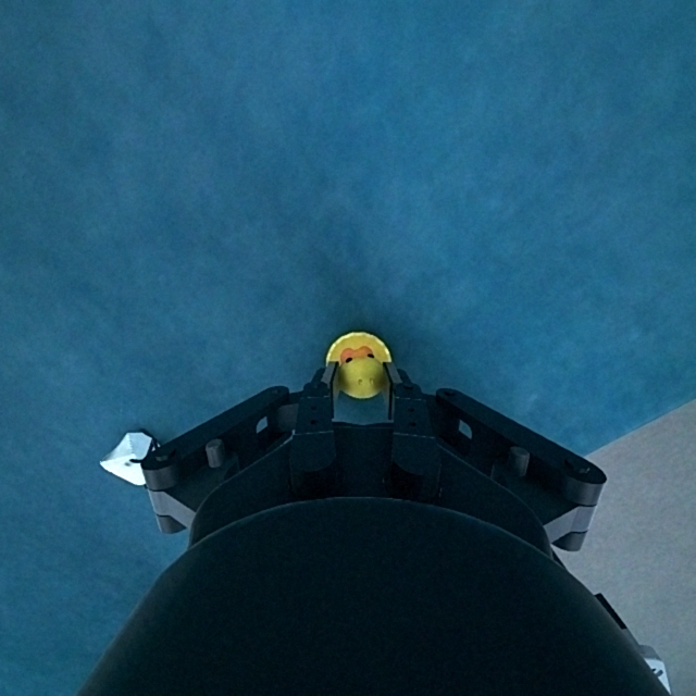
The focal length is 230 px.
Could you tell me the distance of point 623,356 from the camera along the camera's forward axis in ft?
0.586

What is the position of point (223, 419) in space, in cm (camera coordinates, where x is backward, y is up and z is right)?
(-9.0, -2.7, -4.8)

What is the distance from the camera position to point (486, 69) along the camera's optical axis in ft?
0.450

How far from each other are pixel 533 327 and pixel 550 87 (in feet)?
0.474

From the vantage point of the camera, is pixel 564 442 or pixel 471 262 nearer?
pixel 471 262

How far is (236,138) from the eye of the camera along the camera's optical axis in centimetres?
15.4

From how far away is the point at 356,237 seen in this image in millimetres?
166

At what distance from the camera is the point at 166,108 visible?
15.1 centimetres

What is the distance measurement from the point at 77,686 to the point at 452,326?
765mm

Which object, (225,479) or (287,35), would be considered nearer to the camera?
(225,479)

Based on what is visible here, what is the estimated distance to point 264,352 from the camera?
0.194 metres

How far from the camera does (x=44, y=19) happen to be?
0.466ft

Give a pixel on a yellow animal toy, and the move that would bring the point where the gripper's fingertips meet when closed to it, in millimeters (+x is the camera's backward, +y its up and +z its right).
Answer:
[361, 362], offset (7, 11, 0)

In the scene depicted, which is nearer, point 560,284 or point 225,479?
point 225,479

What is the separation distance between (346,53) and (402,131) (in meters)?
0.052

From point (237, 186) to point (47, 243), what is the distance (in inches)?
6.21

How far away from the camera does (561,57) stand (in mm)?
134

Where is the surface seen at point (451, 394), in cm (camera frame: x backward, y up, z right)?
(-10.6, -2.1, 4.7)
